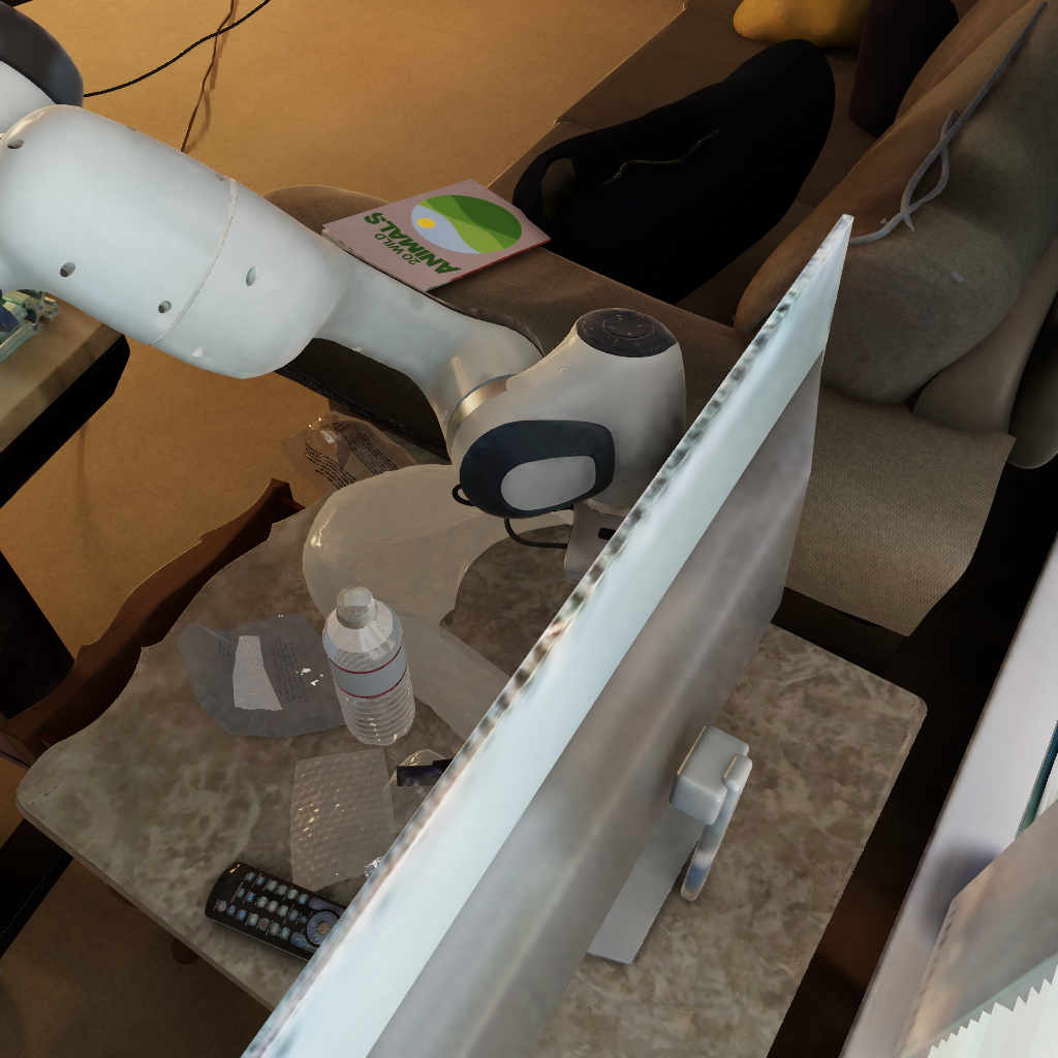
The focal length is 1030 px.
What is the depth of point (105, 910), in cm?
137.7
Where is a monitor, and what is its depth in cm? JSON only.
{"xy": [687, 592], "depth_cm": 63.2}
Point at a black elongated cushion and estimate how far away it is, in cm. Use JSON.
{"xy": [736, 155], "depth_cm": 123.8}
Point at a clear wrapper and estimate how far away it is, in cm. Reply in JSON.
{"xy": [260, 698], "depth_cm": 94.4}
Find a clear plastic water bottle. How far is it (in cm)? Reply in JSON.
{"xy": [382, 694], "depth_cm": 85.2}
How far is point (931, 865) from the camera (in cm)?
92.0
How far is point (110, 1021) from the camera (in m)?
1.293
